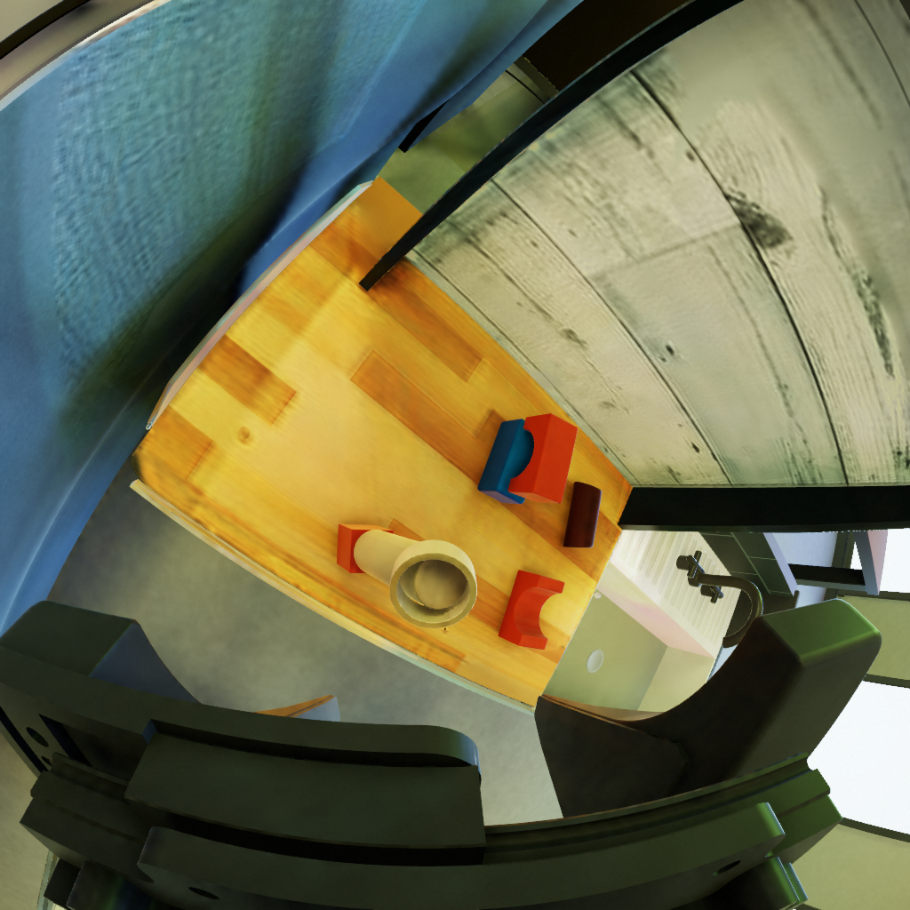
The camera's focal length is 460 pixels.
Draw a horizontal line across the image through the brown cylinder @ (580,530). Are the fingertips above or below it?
Below

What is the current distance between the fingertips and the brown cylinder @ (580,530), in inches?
10.8 inches

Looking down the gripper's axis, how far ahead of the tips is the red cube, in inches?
5.9 inches

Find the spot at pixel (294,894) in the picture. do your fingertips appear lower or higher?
Higher

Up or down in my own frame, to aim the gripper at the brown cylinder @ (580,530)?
Down

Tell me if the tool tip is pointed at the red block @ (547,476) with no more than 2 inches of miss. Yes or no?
No

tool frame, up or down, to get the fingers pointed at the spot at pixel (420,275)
Up

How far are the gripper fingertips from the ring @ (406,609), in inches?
2.7 inches

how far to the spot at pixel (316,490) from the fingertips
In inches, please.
7.6 inches

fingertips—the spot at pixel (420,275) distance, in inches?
12.1 inches

